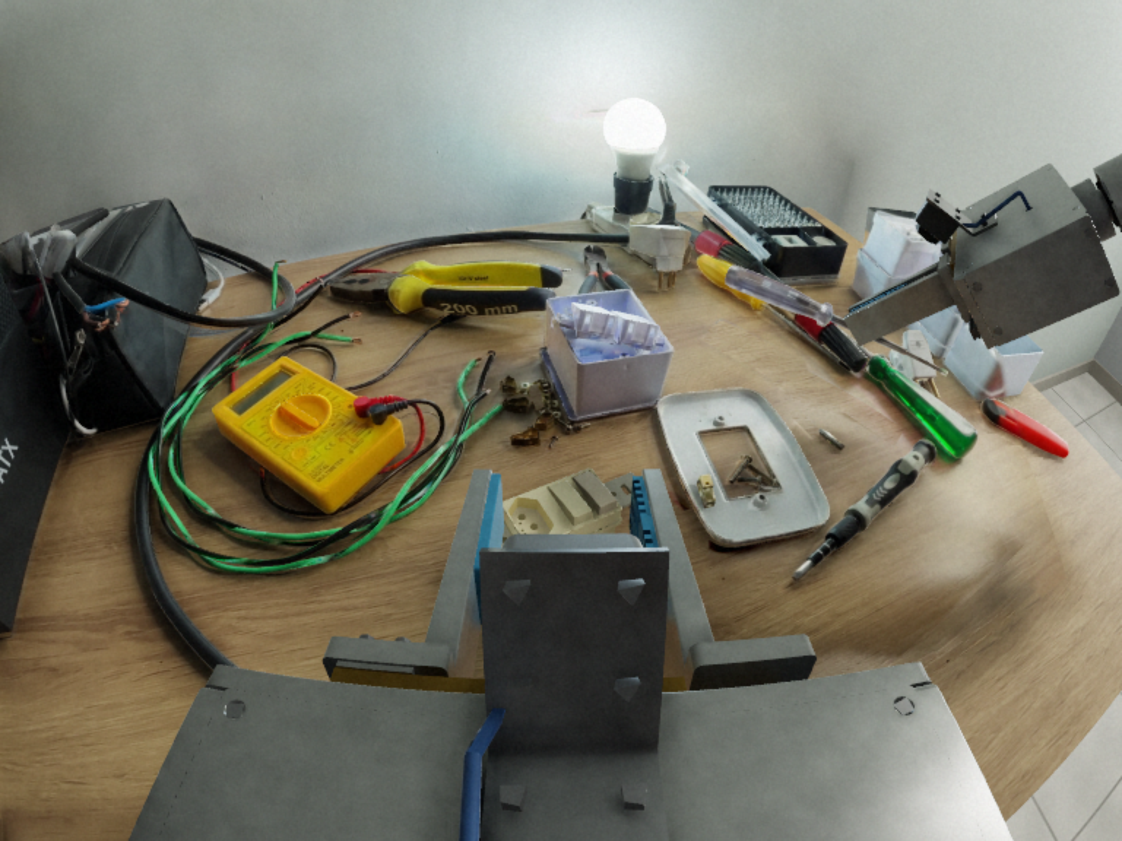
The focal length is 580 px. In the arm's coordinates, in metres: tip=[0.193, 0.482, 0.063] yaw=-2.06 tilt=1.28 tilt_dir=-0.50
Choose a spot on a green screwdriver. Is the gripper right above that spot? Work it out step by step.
Green screwdriver: pixel (951, 434)
Spot straight below the gripper: (556, 650)
Offset right in the picture ≈ 0.294 m
Offset up in the picture ≈ 0.141 m
Picture right, in the arm's axes = (cos(yaw), sin(yaw)) = (cos(-2.06), sin(-2.06)) = (-0.470, -0.883)
Picture up, in the arm's axes = (-sin(yaw), cos(yaw)) = (0.883, -0.470)
Move = offset right × picture right + offset up × picture up = 0.294 × (-0.470, -0.883) + 0.141 × (0.883, -0.470) = (-0.014, -0.326) m
Target = tip + move = (0.193, 0.482) + (-0.014, -0.326) = (0.179, 0.156) m
Length of the move = √((-0.014)² + (-0.326)²) = 0.326 m
Lined up (within 0.02 m)? 0.326 ≥ 0.02, so no
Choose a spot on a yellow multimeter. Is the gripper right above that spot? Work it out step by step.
Yellow multimeter: pixel (265, 424)
Spot straight below the gripper: (556, 650)
Offset right in the picture ≈ -0.189 m
Offset up in the picture ≈ 0.125 m
Picture right, in the arm's axes = (cos(yaw), sin(yaw)) = (cos(-2.06), sin(-2.06)) = (-0.470, -0.883)
Picture up, in the arm's axes = (-sin(yaw), cos(yaw)) = (0.883, -0.470)
Move = offset right × picture right + offset up × picture up = -0.189 × (-0.470, -0.883) + 0.125 × (0.883, -0.470) = (0.199, 0.108) m
Target = tip + move = (0.193, 0.482) + (0.199, 0.108) = (0.392, 0.590) m
Length of the move = √(0.199² + 0.108²) = 0.226 m
Lined up (within 0.02 m)? 0.226 ≥ 0.02, so no
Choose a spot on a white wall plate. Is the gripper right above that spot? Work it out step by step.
White wall plate: pixel (782, 505)
Spot straight below the gripper: (556, 650)
Offset right in the picture ≈ 0.139 m
Offset up in the picture ≈ 0.091 m
Picture right, in the arm's axes = (cos(yaw), sin(yaw)) = (cos(-2.06), sin(-2.06)) = (-0.470, -0.883)
Picture up, in the arm's axes = (-sin(yaw), cos(yaw)) = (0.883, -0.470)
Move = offset right × picture right + offset up × picture up = 0.139 × (-0.470, -0.883) + 0.091 × (0.883, -0.470) = (0.015, -0.166) m
Target = tip + move = (0.193, 0.482) + (0.015, -0.166) = (0.208, 0.316) m
Length of the move = √(0.015² + (-0.166)²) = 0.167 m
Lined up (within 0.02 m)? 0.167 ≥ 0.02, so no
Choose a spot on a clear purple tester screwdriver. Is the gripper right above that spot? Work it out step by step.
Clear purple tester screwdriver: pixel (813, 308)
Spot straight below the gripper: (556, 650)
Offset right in the picture ≈ 0.172 m
Offset up in the picture ≈ 0.200 m
Picture right, in the arm's axes = (cos(yaw), sin(yaw)) = (cos(-2.06), sin(-2.06)) = (-0.470, -0.883)
Picture up, in the arm's axes = (-sin(yaw), cos(yaw)) = (0.883, -0.470)
Move = offset right × picture right + offset up × picture up = 0.172 × (-0.470, -0.883) + 0.200 × (0.883, -0.470) = (0.096, -0.246) m
Target = tip + move = (0.193, 0.482) + (0.096, -0.246) = (0.289, 0.236) m
Length of the move = √(0.096² + (-0.246)²) = 0.264 m
Lined up (within 0.02 m)? 0.264 ≥ 0.02, so no
